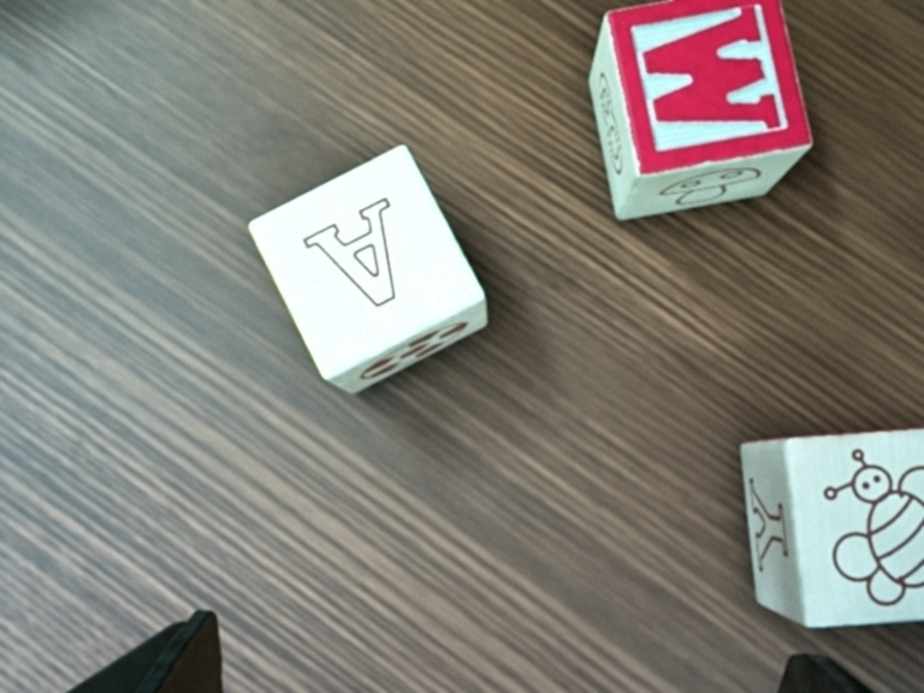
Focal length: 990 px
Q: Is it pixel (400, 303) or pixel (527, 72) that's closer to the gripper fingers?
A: Pixel (400, 303)
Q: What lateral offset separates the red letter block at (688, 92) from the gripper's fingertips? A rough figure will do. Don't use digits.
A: Right: three centimetres
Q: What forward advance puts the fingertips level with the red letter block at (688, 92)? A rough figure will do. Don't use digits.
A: Ten centimetres
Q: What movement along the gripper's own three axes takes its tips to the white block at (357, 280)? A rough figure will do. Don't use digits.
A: Left: three centimetres, up: one centimetre and forward: eight centimetres
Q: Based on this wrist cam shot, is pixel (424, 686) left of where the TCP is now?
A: Yes
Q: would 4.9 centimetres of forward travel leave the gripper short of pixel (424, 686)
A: Yes
